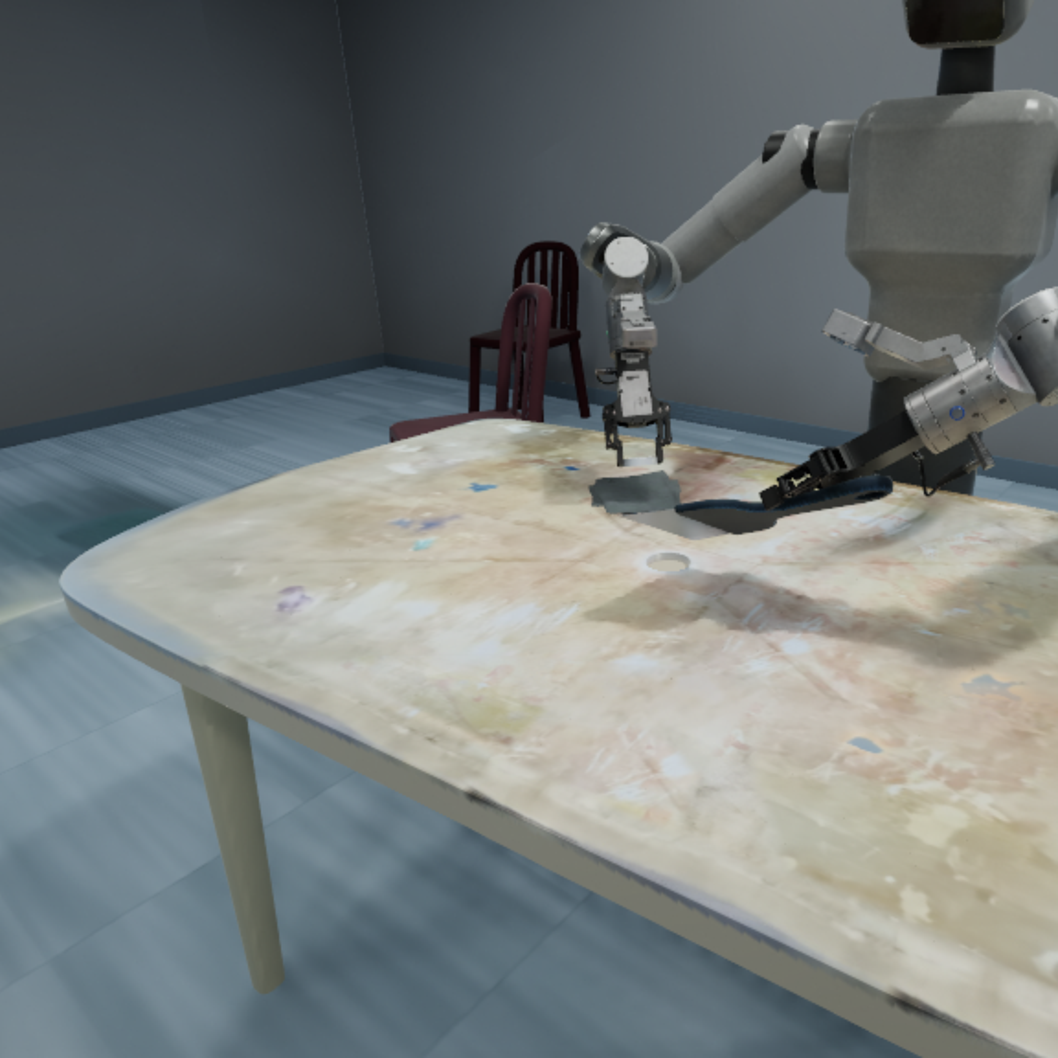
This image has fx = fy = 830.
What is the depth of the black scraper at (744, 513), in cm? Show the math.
Physical size ~ 23.1 cm
Edges: (655, 527), (892, 492)
Size in pixels = sqrt((892 - 655)**2 + (527 - 492)**2) = 240 px
Distance = focal length * physical size / size in pixels = 830 * 23.1 / 240 = 79.9 cm
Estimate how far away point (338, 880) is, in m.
1.45
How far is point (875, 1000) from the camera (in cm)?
45.4
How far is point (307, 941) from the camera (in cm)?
133.9
